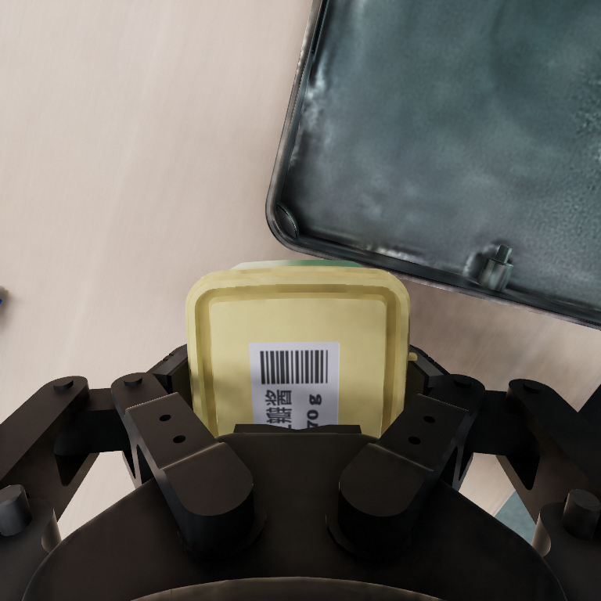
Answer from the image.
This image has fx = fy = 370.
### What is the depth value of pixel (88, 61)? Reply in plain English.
In this image, the depth of pixel (88, 61) is roughly 0.195 m.

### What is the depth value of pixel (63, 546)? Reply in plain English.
In this image, the depth of pixel (63, 546) is roughly 0.060 m.

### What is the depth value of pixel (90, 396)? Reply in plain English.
In this image, the depth of pixel (90, 396) is roughly 0.108 m.

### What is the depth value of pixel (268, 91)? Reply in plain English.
In this image, the depth of pixel (268, 91) is roughly 0.199 m.

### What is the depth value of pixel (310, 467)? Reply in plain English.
In this image, the depth of pixel (310, 467) is roughly 0.076 m.

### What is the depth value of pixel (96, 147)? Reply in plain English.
In this image, the depth of pixel (96, 147) is roughly 0.208 m.

